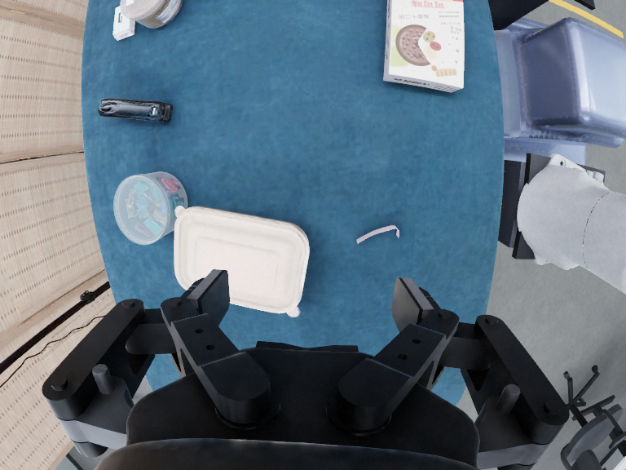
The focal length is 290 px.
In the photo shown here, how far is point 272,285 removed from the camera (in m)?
0.375

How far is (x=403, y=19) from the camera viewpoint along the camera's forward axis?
0.942ft

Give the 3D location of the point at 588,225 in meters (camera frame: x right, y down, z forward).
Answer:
(0.325, -0.011, 0.237)

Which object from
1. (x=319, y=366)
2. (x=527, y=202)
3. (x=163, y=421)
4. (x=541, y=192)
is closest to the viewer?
(x=163, y=421)

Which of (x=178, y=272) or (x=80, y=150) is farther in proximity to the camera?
(x=80, y=150)

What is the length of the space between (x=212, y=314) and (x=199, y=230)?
0.268 meters

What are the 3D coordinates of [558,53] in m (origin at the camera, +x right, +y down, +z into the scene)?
(0.433, -0.320, 0.313)

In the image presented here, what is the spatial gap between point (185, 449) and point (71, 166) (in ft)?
3.940

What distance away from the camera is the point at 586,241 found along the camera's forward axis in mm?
240

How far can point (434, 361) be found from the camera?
76mm

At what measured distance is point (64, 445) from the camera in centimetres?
55.4

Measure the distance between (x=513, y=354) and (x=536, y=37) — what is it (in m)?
0.631

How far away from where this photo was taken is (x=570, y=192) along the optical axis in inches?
11.04

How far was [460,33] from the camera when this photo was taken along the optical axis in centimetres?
28.3

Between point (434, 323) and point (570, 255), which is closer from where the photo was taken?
point (434, 323)

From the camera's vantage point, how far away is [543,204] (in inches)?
12.81

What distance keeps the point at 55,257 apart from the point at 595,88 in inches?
57.57
